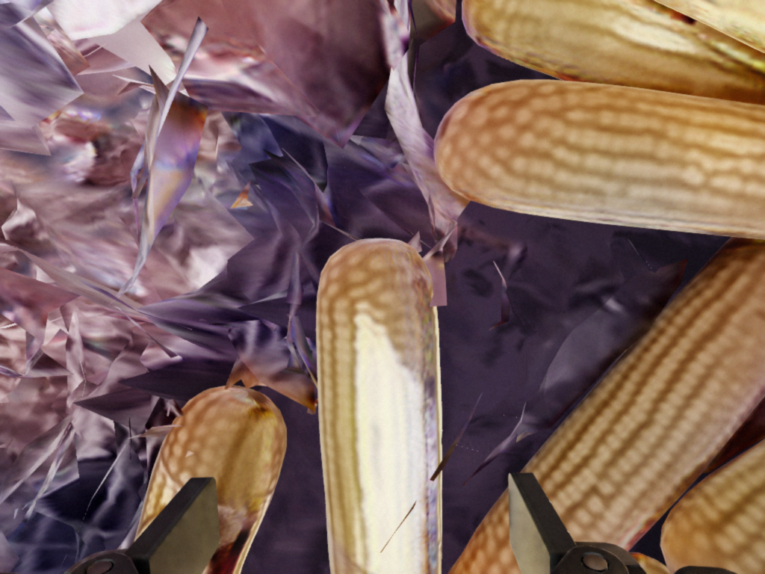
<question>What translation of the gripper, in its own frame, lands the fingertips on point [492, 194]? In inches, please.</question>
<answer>right 1.9, then up 3.8, then forward 2.1</answer>
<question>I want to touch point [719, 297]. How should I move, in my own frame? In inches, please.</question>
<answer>right 6.0, then up 2.0, then forward 2.7</answer>
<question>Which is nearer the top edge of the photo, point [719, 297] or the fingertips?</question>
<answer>point [719, 297]</answer>
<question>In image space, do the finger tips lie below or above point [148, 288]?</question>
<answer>below</answer>
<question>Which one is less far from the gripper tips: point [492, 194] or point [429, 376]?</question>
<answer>point [429, 376]</answer>
